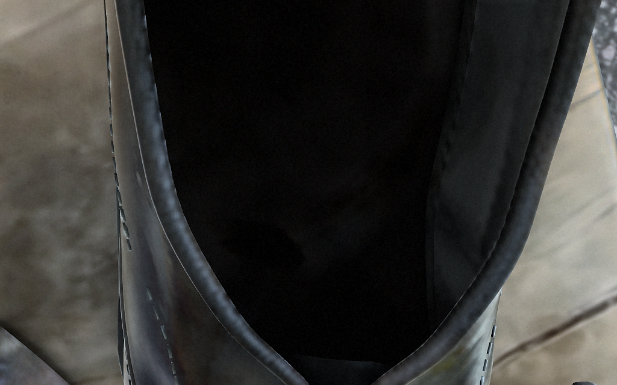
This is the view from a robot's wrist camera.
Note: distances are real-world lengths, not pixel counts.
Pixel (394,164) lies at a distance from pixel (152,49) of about 62 millimeters.
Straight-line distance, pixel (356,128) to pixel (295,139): 15 millimeters.
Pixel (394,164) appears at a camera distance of 154 millimeters.
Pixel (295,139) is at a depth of 151 millimeters.
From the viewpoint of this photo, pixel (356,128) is 149 millimeters away.
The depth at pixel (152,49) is 140 millimeters.
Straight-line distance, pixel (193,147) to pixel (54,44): 45 millimeters.
